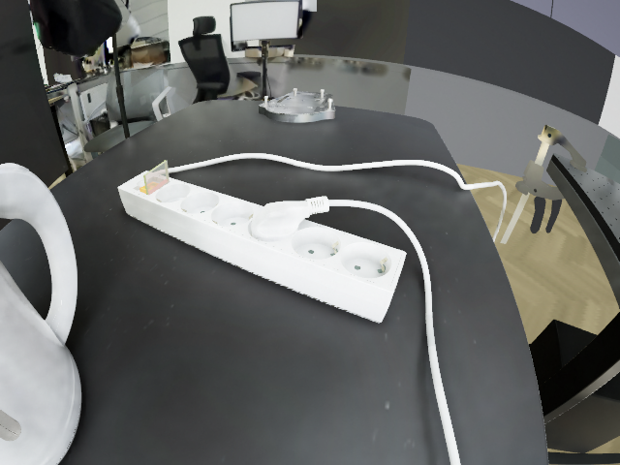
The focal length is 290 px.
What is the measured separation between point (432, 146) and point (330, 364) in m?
0.504

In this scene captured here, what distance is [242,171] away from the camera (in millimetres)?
415

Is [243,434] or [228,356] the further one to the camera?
[228,356]

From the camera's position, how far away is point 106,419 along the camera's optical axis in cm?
13.6

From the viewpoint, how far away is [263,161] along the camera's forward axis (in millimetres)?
445

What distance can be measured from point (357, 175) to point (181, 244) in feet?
0.852

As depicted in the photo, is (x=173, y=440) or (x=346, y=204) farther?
(x=346, y=204)

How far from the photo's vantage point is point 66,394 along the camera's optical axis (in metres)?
0.122

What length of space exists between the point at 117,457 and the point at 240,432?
8.6 centimetres

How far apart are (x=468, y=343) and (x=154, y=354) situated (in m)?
0.242

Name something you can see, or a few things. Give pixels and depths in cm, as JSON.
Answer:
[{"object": "metal plate", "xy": [292, 103], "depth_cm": 68.6}, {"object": "white power strip", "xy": [201, 224], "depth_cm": 25.0}, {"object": "power strip cable", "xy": [354, 167], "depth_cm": 41.9}, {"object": "power cord", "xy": [450, 447], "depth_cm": 12.1}]

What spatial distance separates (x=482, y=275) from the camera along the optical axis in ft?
0.856

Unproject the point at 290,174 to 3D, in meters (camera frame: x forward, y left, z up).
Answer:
(0.410, 0.028, 0.082)

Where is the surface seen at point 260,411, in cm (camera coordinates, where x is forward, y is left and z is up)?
(16.0, 3.1, -11.3)

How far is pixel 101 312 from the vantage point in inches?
8.11

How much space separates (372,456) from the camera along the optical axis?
0.137 metres

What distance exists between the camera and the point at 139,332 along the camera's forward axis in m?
0.197

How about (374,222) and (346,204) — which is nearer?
(346,204)
